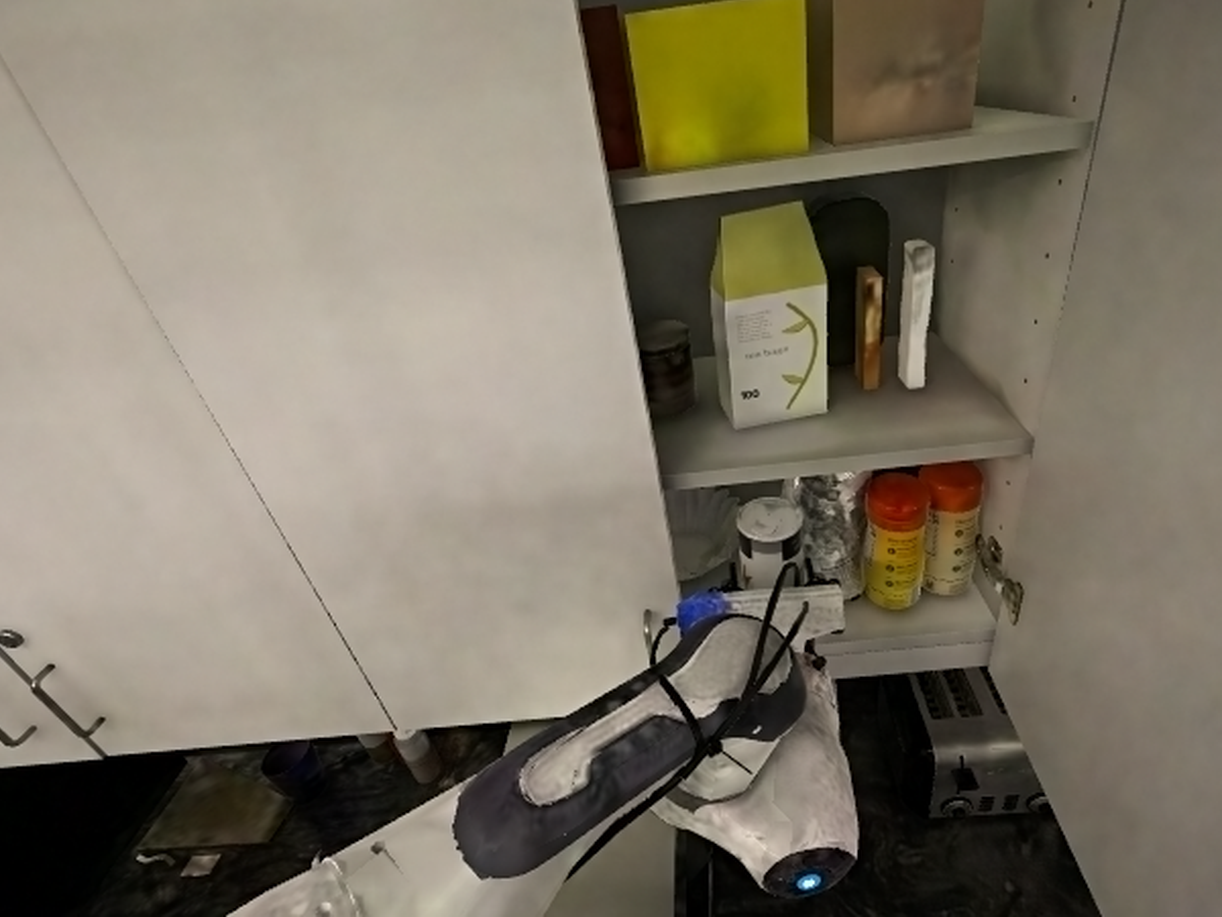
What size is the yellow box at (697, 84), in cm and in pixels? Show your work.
Real span: about 13.3 cm
Opposite edges: (635, 93), (806, 70)
Apparent span = sqrt((806 - 635)^2 + (93 - 70)^2) = 173 px
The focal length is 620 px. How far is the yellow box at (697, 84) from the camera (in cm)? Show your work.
Distance = focal length * real span / apparent span = 620 * 13.3 / 173 = 47.7 cm
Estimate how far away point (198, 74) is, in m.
0.431
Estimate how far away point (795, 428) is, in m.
0.691
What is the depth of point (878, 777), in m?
1.136
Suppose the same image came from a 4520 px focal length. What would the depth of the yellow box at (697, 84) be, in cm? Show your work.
Distance = focal length * real span / apparent span = 4520 * 13.3 / 173 = 347.5 cm
